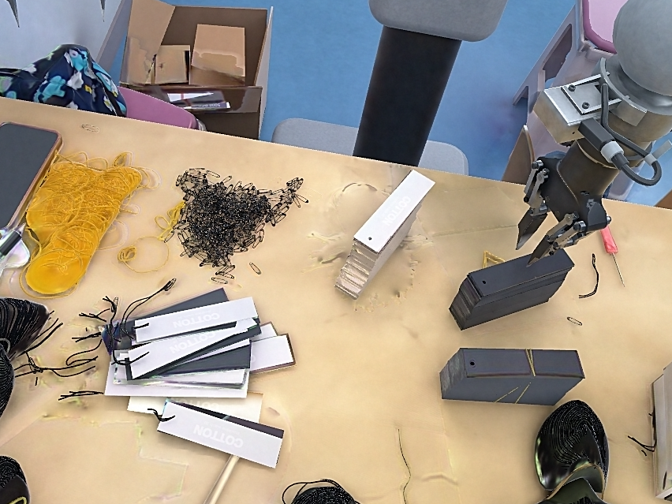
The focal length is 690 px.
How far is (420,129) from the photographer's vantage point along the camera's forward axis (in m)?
1.208

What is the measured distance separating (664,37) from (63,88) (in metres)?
0.940

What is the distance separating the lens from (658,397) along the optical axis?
770 millimetres

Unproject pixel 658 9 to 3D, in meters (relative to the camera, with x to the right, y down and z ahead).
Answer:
(0.230, -0.173, 0.483)

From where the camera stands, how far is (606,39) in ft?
5.474

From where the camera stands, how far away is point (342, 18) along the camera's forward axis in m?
2.329

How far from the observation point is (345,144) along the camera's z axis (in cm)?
163.2

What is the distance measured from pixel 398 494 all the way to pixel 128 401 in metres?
0.284

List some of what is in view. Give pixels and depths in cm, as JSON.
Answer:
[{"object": "dark tag", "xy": [514, 271], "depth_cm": 76.9}, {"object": "black phone", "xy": [15, 158], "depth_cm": 83.3}, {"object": "finished tag", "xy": [217, 341], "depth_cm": 73.2}]

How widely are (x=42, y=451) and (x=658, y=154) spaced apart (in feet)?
1.966

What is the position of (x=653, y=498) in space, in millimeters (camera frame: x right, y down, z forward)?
(332, 257, 722)

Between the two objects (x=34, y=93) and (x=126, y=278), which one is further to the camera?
(x=34, y=93)

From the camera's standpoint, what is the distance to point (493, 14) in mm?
984

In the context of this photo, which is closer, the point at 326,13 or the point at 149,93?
the point at 149,93

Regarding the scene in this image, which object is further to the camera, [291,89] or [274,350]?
[291,89]

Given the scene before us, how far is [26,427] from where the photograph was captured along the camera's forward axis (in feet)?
2.207

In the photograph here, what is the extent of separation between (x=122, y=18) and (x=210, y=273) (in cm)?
154.4

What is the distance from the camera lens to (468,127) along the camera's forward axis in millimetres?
2107
